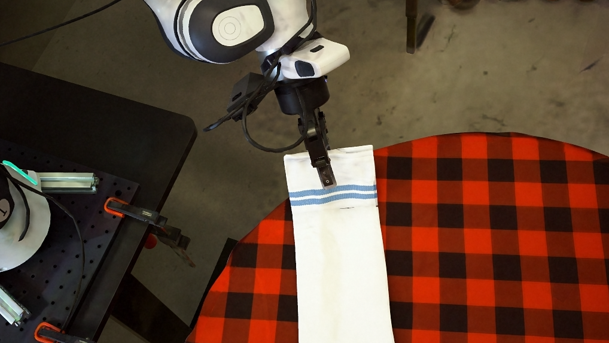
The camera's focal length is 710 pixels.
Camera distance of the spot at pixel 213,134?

2.08 metres from the camera.

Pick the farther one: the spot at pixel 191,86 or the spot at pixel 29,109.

That would be the spot at pixel 191,86.

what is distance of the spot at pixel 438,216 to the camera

1.11 metres or so.

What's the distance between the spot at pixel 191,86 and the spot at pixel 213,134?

~0.19 metres

